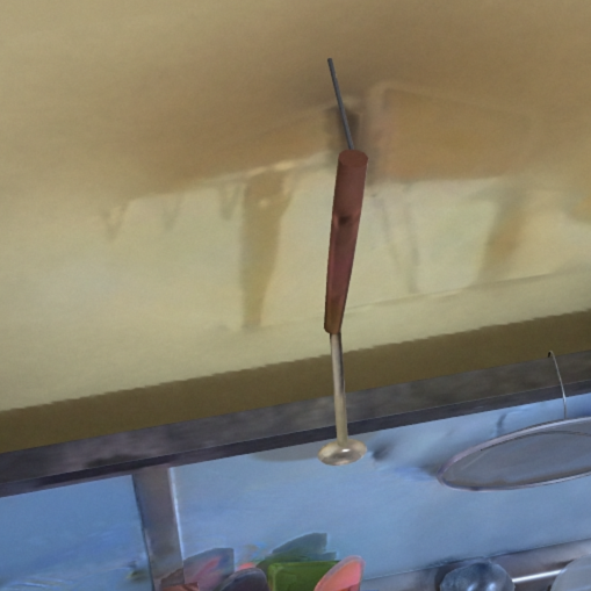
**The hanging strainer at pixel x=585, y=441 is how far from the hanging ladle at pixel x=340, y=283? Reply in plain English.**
Around 1.1 ft, point to point.

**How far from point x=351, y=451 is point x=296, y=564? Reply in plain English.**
They're about 1.0 ft apart.

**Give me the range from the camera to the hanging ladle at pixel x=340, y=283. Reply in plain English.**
Maybe 3.6 ft.

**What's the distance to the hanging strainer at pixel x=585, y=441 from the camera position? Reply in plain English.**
Close to 4.5 ft.

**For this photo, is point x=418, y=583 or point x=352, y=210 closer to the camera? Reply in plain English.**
Point x=352, y=210 is in front.

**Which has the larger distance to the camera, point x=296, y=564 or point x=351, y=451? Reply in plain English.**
The farther one is point x=296, y=564.

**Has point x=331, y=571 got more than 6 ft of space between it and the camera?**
No.

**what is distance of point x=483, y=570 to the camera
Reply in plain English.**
I'd estimate 5.2 ft.

